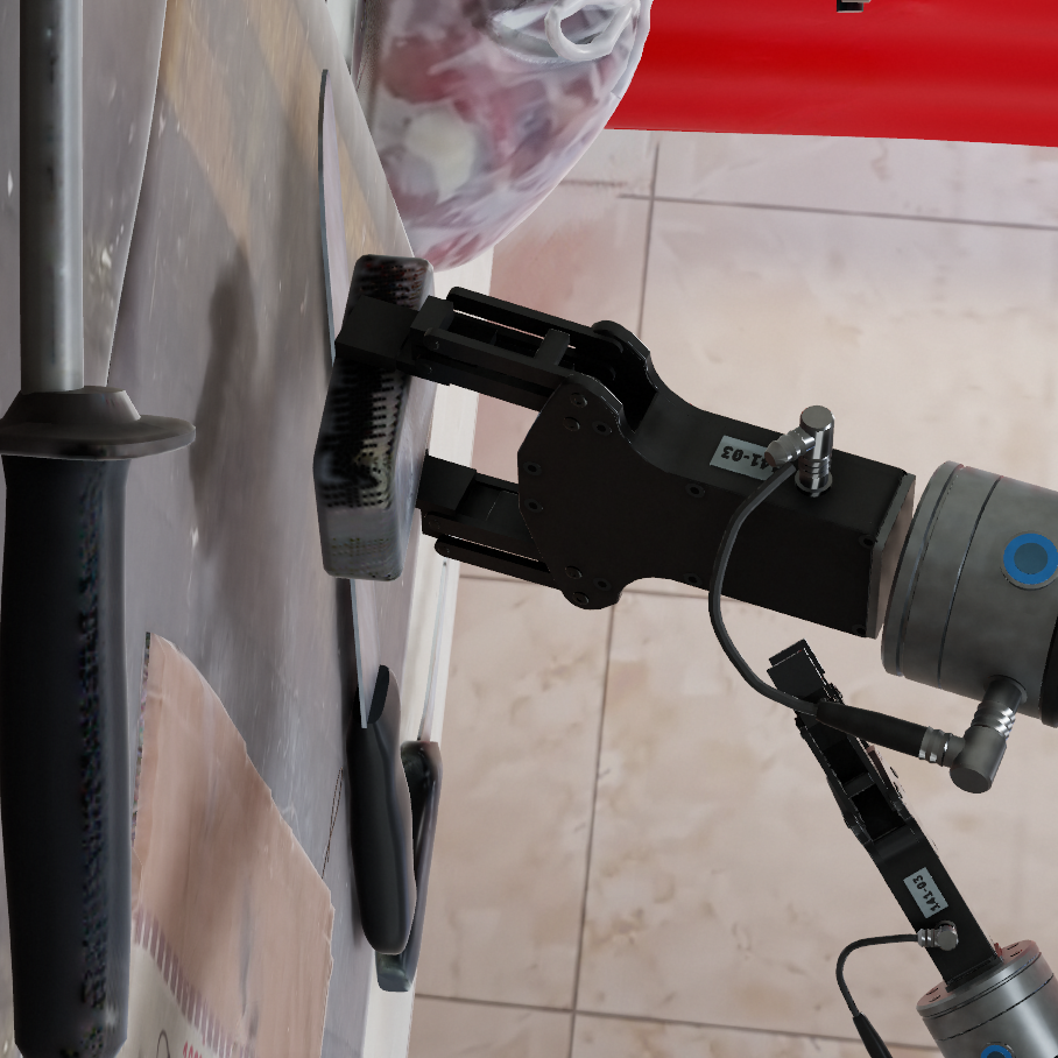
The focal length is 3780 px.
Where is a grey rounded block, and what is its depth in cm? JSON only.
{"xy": [369, 522], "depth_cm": 97.0}
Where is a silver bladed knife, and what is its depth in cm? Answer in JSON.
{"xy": [375, 880], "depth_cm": 135.0}
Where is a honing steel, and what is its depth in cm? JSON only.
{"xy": [51, 851], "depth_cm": 72.3}
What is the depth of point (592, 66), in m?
1.441
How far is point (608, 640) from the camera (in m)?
2.861
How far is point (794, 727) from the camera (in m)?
2.827
